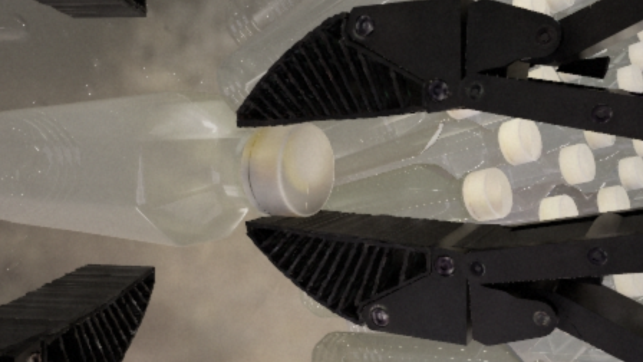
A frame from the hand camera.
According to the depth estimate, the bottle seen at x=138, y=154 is sixteen centimetres from the camera.
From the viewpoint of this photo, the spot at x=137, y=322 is seventeen centimetres away.
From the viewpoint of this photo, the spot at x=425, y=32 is twelve centimetres away.
